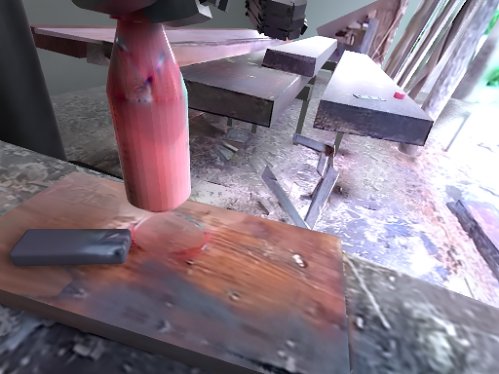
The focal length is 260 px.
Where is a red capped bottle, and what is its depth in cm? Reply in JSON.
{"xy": [156, 104], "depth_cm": 18.0}
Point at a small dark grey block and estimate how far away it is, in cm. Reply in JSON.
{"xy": [27, 252], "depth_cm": 20.6}
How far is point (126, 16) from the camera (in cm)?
15.9
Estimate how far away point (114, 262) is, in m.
0.223
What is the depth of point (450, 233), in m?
1.618
